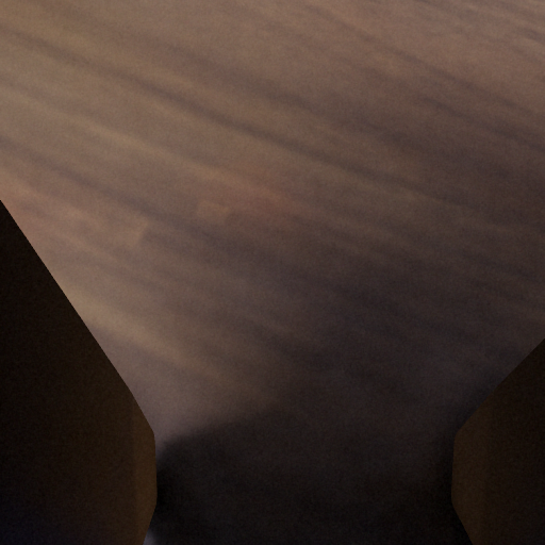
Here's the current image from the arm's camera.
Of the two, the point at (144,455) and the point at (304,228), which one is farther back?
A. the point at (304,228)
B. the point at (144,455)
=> A.
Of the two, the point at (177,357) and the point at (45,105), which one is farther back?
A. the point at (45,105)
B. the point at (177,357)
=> A.
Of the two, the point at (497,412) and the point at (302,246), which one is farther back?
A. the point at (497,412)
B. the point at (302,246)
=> B.
